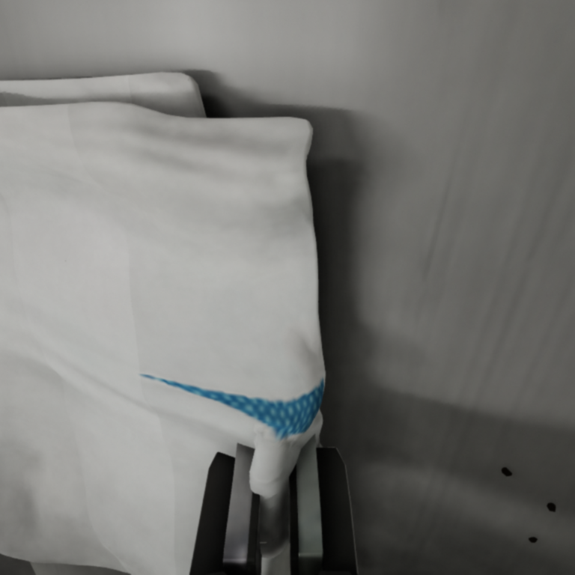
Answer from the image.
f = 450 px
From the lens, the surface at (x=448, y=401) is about 125 mm away.
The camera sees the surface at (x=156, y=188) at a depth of 83 mm.
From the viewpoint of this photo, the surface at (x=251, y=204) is 82 mm away.
